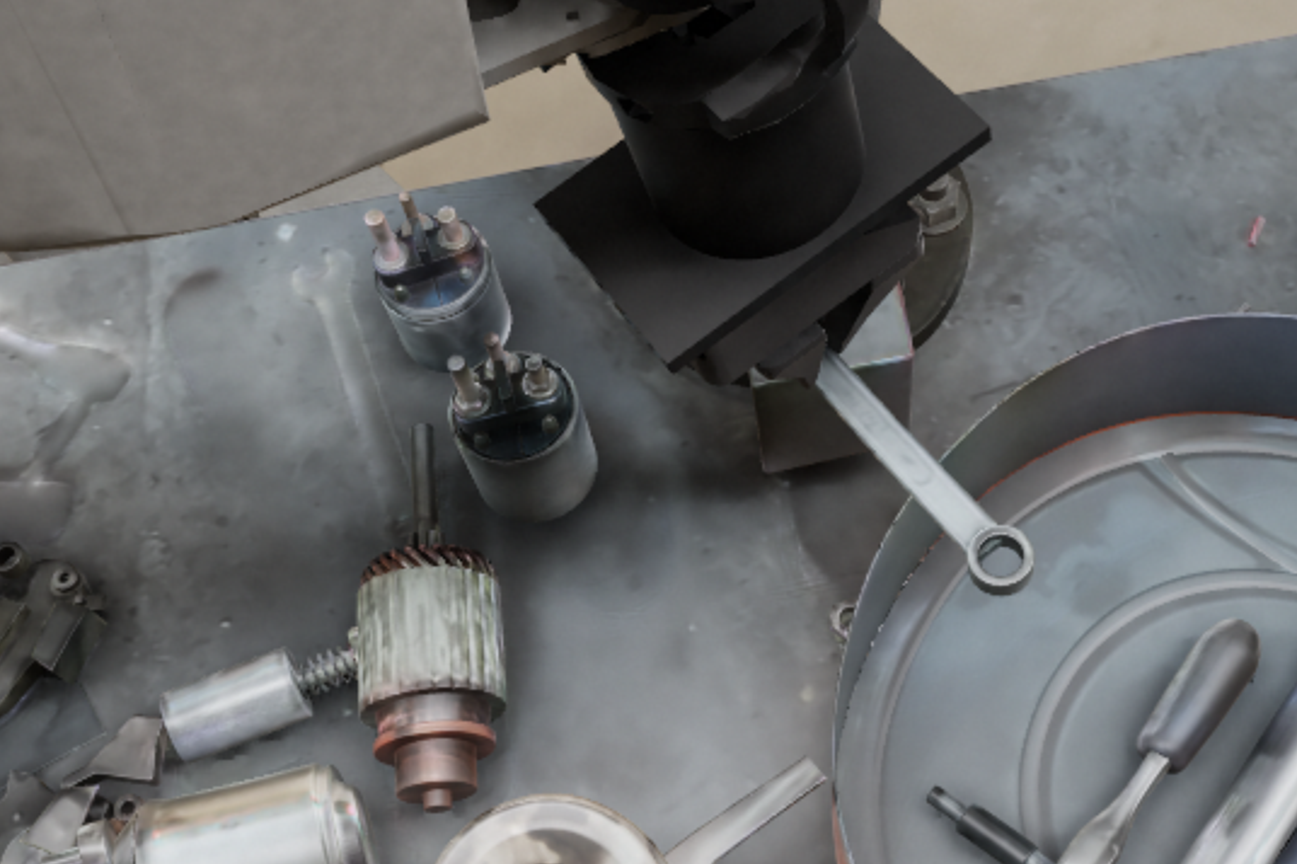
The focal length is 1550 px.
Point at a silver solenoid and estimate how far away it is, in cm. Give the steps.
Position in the image: (439, 281)
Opposite edges: (384, 306), (489, 254)
Apparent size = sqrt((489 - 384)**2 + (306 - 254)**2) = 117 px
True size ~ 4.7 cm
Distance = focal length * true size / apparent size = 1550 * 4.7 / 117 = 62.3 cm
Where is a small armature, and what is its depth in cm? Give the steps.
Position in the image: (434, 746)
Opposite edges: (358, 618), (500, 618)
Apparent size = 500 - 358 = 142 px
True size ~ 5.2 cm
Distance = focal length * true size / apparent size = 1550 * 5.2 / 142 = 56.8 cm
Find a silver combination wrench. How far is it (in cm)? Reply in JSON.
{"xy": [874, 427], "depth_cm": 47.7}
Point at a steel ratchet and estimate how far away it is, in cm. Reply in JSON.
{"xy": [1240, 647], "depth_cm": 56.0}
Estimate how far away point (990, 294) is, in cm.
66.0
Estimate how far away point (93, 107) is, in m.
0.268
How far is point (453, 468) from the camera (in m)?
0.644
